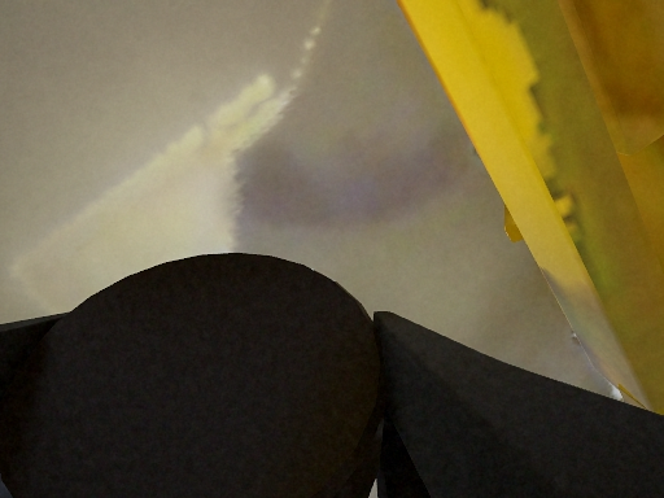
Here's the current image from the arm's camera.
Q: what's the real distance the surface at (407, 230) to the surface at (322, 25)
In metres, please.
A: Around 0.043 m.
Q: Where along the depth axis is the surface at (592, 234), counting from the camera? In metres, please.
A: 0.042 m or so.
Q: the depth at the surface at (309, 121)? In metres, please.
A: It's about 0.086 m away.
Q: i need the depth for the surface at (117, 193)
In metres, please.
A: 0.086 m, roughly.
